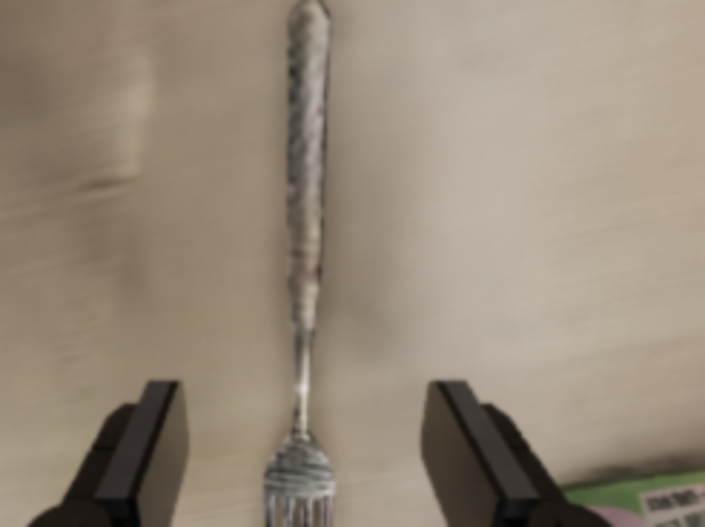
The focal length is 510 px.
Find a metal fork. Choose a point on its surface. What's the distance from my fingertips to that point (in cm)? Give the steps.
Where the fingertips would meet: pixel (306, 423), depth ≈ 11.4 cm
Metal fork: pixel (302, 474), depth ≈ 16.4 cm
Forward = object depth - fingertip depth = 16.4 - 11.4 = 5.0 cm
Right of the fingertips ≈ 0.1 cm
Down from the fingertips ≈ 2.6 cm
Total distance = √(forward² + right² + down²) = √(5.0² + 0.1² + 2.6²) = 5.6 cm
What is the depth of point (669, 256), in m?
0.135
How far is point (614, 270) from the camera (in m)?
0.136
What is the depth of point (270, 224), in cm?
13.1
